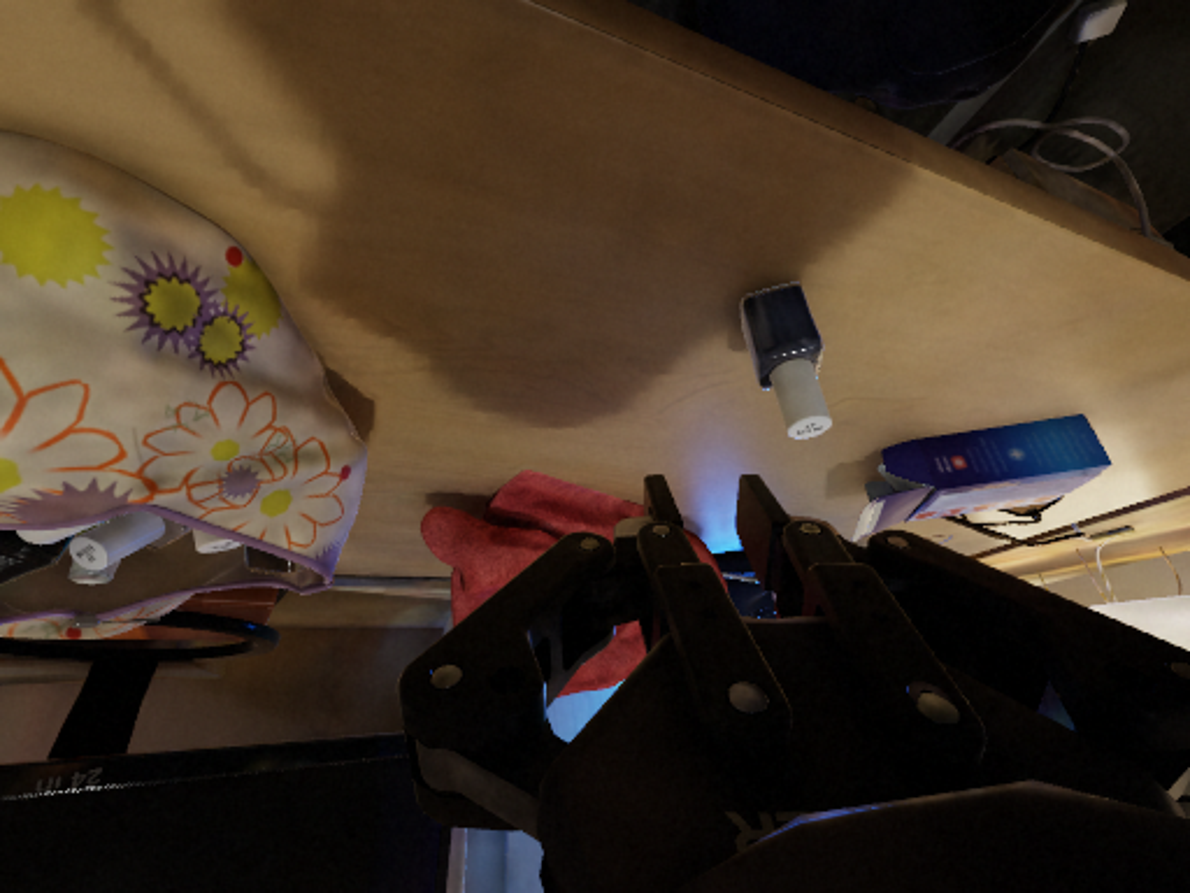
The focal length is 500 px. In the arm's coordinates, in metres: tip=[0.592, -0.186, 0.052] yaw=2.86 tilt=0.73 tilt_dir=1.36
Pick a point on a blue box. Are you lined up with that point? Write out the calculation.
Blue box: at (1072, 482)
Where the gripper would land, going straight down: (664, 300)
Gap right in the picture ≈ 0.280 m
Gap up in the picture ≈ -0.148 m
Picture right, in the arm's axes = (cos(yaw), sin(yaw)) = (cos(2.86), sin(2.86)) = (-0.961, 0.278)
Picture up, in the arm's axes = (-sin(yaw), cos(yaw)) = (-0.278, -0.961)
Move = gap right × picture right + gap up × picture up = 0.280 × (-0.961, 0.278) + (-0.148) × (-0.278, -0.961) = (-0.228, 0.220) m
Goal = tip + move = (0.592, -0.186) + (-0.228, 0.220) = (0.364, 0.034) m
Distance to move = √((-0.228)² + 0.220²) = 0.317 m
Lined up (within 0.02 m)? 0.317 ≥ 0.02, so no
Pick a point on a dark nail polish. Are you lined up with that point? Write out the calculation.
Dark nail polish: at (777, 326)
Where the gripper would land, going straight down: (664, 300)
Gap right in the picture ≈ 0.043 m
Gap up in the picture ≈ 0.004 m
Picture right, in the arm's axes = (cos(yaw), sin(yaw)) = (cos(2.86), sin(2.86)) = (-0.961, 0.278)
Picture up, in the arm's axes = (-sin(yaw), cos(yaw)) = (-0.278, -0.961)
Move = gap right × picture right + gap up × picture up = 0.043 × (-0.961, 0.278) + 0.004 × (-0.278, -0.961) = (-0.042, 0.008) m
Goal = tip + move = (0.592, -0.186) + (-0.042, 0.008) = (0.550, -0.178) m
Distance to move = √((-0.042)² + 0.008²) = 0.043 m
Lined up (within 0.02 m)? 0.043 ≥ 0.02, so no
